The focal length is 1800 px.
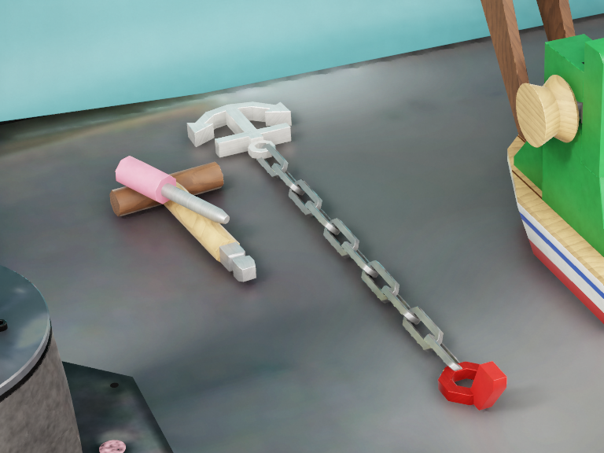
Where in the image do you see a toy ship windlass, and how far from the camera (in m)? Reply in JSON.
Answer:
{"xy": [534, 104], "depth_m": 0.866}

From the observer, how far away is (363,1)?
1.15m

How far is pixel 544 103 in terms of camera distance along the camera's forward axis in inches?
33.84

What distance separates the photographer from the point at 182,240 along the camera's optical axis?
0.99 meters

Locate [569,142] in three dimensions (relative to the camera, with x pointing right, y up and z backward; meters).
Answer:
(0.131, 0.041, -0.882)

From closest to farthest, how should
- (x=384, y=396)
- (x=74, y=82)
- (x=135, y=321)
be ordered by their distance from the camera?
(x=384, y=396) → (x=135, y=321) → (x=74, y=82)

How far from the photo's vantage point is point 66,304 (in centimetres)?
93.4

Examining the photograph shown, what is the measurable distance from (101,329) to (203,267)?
76 mm

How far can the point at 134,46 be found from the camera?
1108mm

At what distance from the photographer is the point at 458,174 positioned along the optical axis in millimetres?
1035

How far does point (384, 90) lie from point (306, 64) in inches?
2.17

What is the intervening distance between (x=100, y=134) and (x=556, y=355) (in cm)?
35.8

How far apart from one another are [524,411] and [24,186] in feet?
1.18

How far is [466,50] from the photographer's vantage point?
118.3 centimetres

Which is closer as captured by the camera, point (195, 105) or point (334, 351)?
point (334, 351)

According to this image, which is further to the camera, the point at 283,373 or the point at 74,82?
the point at 74,82

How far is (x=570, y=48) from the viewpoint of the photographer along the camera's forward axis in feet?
2.87

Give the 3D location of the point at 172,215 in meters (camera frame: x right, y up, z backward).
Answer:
(-0.072, 0.006, -1.011)

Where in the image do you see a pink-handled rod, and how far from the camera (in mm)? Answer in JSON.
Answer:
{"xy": [141, 183], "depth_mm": 991}
